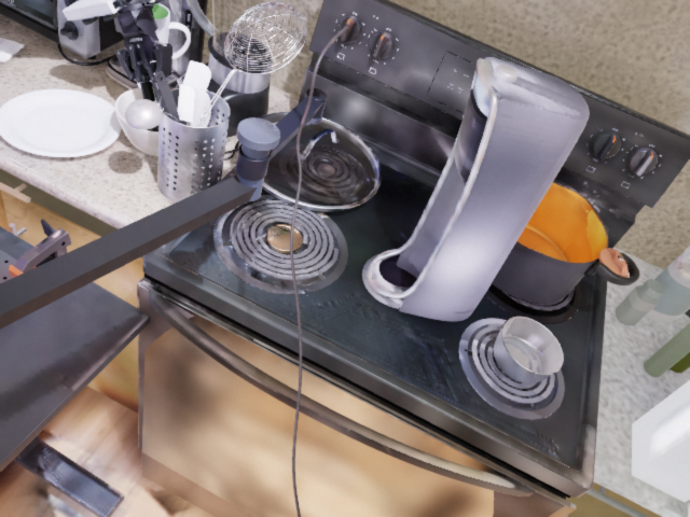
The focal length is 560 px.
Operator: Can you measure the white plate at pixel (x=54, y=115) to the steel utensil holder at pixel (x=220, y=130), in cm?
Robot: 40.6 cm
Operator: Can you measure the point at (x=573, y=133) to the wire skimmer strainer at pixel (x=225, y=45), in cm?
Robot: 63.3 cm
Operator: Can you measure the grey soda maker at pixel (x=427, y=281) to the point at (x=16, y=231), in cm?
Robot: 85.2 cm
Operator: Can you measure the point at (x=640, y=296) to the point at (x=362, y=516), in cm?
Robot: 69.6 cm
Operator: Can you measure the point at (x=356, y=507) to the point at (x=460, y=205), in cm?
Robot: 65.5 cm
Operator: Depth of the white plate at pixel (x=54, y=115) from the viewer, in cm?
Robot: 112.4 cm
Operator: Tell me the distance between the camera and the grey soda maker at pixel (x=427, y=281). Use cm.
Robot: 89.7 cm
